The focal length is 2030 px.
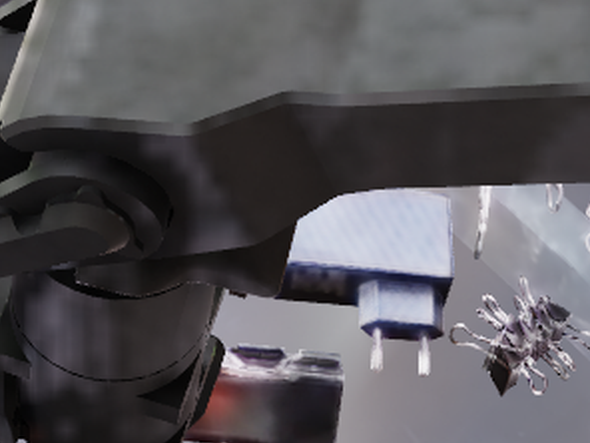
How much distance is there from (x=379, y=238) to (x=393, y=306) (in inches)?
1.07

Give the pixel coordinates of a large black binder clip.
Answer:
(307, 414)

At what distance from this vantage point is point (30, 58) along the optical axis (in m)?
0.485

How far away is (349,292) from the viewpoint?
78.7cm

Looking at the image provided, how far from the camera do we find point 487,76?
445 mm

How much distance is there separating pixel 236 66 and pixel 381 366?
317mm

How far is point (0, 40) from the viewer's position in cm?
53.5

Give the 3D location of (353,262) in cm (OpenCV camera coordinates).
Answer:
(2.2, 1.6, 77.4)

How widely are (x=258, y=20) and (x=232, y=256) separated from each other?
7.7cm

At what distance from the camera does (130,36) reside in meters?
0.477

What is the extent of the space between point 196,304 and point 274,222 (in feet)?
0.245

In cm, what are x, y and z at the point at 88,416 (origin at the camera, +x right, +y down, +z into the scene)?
(-5.9, 5.6, 58.9)

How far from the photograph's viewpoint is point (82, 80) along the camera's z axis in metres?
0.471

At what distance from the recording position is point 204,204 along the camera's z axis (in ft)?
1.577

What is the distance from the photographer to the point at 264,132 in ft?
1.524
